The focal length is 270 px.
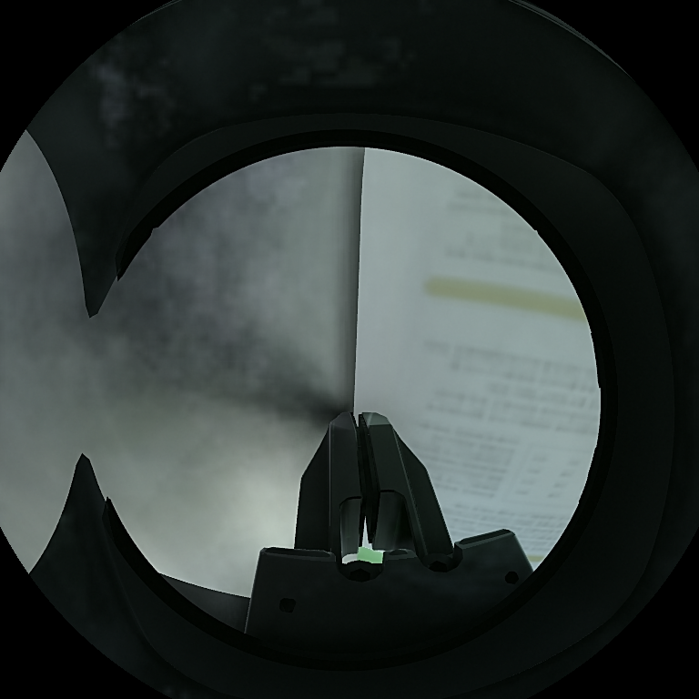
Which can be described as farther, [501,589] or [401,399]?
[401,399]

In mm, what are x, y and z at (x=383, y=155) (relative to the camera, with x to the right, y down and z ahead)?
(11, -61, 70)

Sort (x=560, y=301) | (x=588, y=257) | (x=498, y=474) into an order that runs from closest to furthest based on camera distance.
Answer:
(x=588, y=257) → (x=560, y=301) → (x=498, y=474)

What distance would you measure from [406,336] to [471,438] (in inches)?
1.69

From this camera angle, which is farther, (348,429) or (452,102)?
(348,429)

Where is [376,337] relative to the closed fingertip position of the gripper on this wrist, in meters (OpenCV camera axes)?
(0.006, -0.032, -0.020)

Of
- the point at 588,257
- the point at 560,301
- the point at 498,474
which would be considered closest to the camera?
the point at 588,257

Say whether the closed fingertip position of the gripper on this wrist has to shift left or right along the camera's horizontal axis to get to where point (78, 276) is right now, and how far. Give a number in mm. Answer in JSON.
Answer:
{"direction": "left", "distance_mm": 63}

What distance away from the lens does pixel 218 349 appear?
0.066m

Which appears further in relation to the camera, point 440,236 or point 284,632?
point 440,236

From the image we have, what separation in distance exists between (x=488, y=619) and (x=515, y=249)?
0.261ft

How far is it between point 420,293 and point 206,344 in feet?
0.204

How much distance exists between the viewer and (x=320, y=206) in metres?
0.074

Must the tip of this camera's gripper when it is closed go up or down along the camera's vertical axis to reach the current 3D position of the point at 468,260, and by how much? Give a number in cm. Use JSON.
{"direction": "up", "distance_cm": 5.3}

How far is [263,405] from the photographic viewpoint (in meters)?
0.080

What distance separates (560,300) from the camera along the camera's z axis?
0.199 feet

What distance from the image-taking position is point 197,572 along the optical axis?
0.075 meters

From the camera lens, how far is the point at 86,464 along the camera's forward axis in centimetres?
0.9

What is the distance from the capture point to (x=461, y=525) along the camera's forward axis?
9.7 centimetres

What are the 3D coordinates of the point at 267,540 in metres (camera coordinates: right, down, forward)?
(-0.037, 0.086, 0.097)

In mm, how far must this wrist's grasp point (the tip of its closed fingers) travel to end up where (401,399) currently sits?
25

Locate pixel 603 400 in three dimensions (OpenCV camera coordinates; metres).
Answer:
(0.015, 0.003, 0.010)

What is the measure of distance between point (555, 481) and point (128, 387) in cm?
14.3

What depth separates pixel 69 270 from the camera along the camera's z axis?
0.035 m

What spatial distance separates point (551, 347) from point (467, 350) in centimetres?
2.7

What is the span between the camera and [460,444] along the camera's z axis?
0.284ft

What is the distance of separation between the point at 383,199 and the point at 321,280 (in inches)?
1.26
